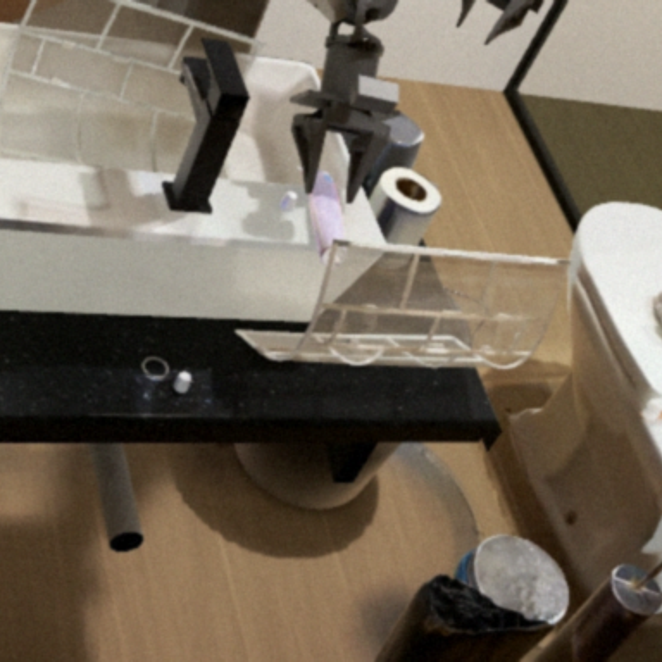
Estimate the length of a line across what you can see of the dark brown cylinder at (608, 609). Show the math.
True span: about 8.3 cm
Endpoints: (592, 594), (634, 632)
Apparent span = sqrt((634 - 592)^2 + (632 - 594)^2) = 57 px
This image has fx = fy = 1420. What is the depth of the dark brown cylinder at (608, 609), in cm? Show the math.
Depth = focal length * true span / apparent span = 1420 * 8.3 / 57 = 206.8 cm
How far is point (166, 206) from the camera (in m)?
1.415
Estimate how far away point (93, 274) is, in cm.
141.8
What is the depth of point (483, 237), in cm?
313.0
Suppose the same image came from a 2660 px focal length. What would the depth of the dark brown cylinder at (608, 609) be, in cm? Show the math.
Depth = focal length * true span / apparent span = 2660 * 8.3 / 57 = 387.3 cm
